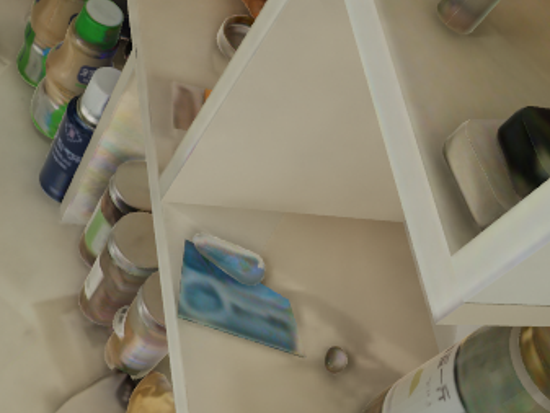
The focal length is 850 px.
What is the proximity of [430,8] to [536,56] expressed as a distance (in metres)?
0.06

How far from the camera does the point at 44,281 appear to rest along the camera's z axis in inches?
30.85

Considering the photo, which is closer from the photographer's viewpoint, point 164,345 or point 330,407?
point 330,407

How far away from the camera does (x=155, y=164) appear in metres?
0.59

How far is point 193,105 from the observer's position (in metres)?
0.62

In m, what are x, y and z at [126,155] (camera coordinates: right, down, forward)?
(-0.130, -0.044, 0.746)

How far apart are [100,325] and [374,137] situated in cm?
36.3

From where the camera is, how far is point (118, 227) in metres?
0.70

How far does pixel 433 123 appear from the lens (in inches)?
12.95

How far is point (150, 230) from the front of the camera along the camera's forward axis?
28.11 inches

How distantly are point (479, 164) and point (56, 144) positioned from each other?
1.815ft

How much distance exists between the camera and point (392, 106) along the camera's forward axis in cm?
33.5

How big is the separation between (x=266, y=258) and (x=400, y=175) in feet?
0.88

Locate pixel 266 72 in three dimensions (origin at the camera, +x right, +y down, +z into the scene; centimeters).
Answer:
(-0.4, -7.4, 47.0)

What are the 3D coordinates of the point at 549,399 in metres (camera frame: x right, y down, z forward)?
(0.136, 0.095, 0.415)

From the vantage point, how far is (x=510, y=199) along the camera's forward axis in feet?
0.98

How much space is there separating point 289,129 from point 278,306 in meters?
0.12

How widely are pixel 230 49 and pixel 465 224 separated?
38.9cm

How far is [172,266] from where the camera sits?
54.7 centimetres
